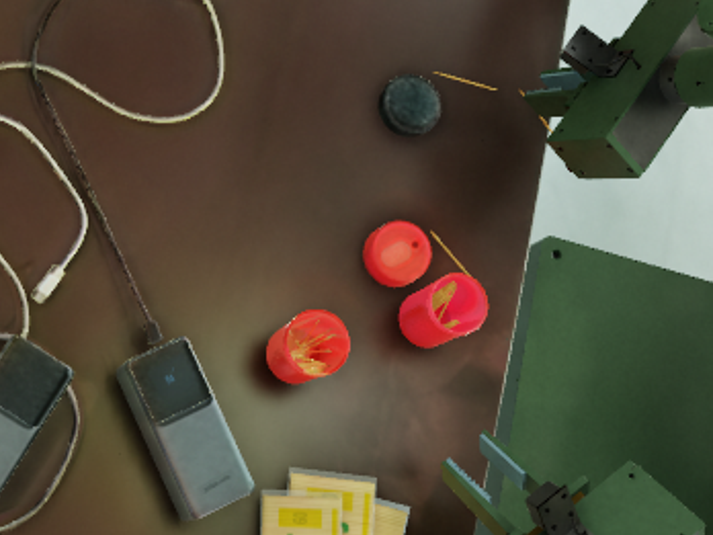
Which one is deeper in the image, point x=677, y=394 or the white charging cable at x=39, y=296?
point x=677, y=394

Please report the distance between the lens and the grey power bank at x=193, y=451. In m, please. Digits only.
1.21

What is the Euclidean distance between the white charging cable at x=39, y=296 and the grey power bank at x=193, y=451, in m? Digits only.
0.17

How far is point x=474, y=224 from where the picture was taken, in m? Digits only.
1.37

